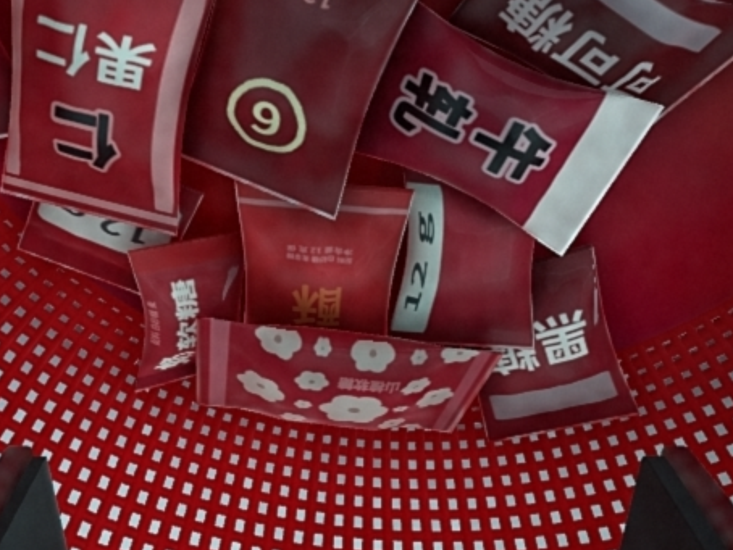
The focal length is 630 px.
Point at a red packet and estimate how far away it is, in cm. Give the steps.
Pixel: (333, 383)
Edges: (197, 361), (476, 395)
Size in pixels = sqrt((476 - 197)**2 + (395 - 361)**2) = 281 px
Actual size ~ 7.1 cm
Depth = focal length * actual size / size in pixels = 630 * 7.1 / 281 = 15.9 cm
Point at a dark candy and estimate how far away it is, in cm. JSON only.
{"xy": [549, 8], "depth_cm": 11.7}
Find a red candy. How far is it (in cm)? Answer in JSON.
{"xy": [522, 163], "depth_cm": 12.5}
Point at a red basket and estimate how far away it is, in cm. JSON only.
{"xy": [696, 176], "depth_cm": 14.4}
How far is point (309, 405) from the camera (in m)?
0.16
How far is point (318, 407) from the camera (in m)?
0.16
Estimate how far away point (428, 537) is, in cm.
16.6
